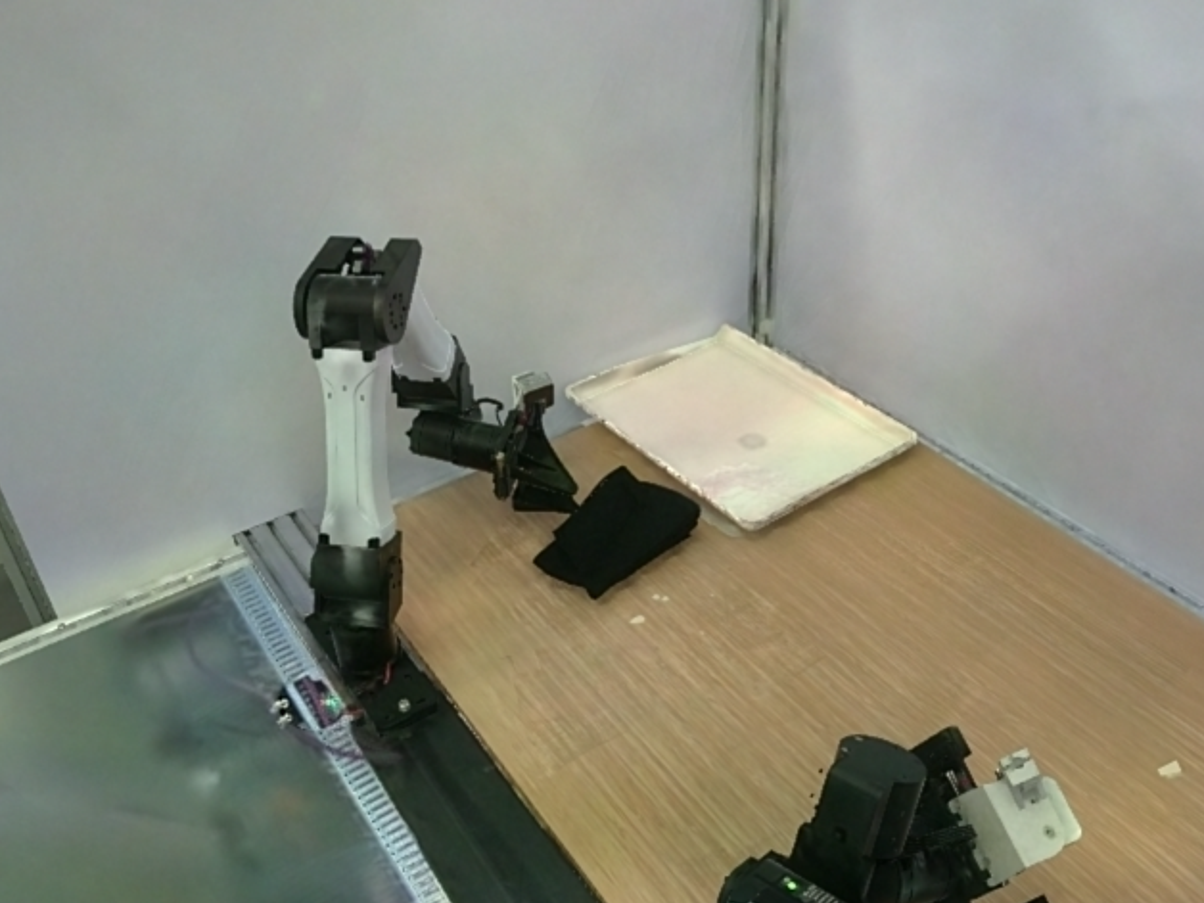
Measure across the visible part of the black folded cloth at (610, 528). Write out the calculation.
Physical size: about 10.3 cm
Edges: (582, 502), (648, 563)
Apparent size = sqrt((648 - 582)^2 + (563 - 502)^2) = 90 px
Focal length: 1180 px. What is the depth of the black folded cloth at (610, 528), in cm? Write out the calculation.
Distance from the camera = focal length * physical size / apparent size = 1180 * 10.3 / 90 = 135.0 cm
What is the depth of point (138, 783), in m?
1.16
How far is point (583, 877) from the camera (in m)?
1.05
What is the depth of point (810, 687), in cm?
120.4
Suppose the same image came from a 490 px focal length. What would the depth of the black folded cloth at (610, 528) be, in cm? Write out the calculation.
Distance from the camera = focal length * physical size / apparent size = 490 * 10.3 / 90 = 56.1 cm
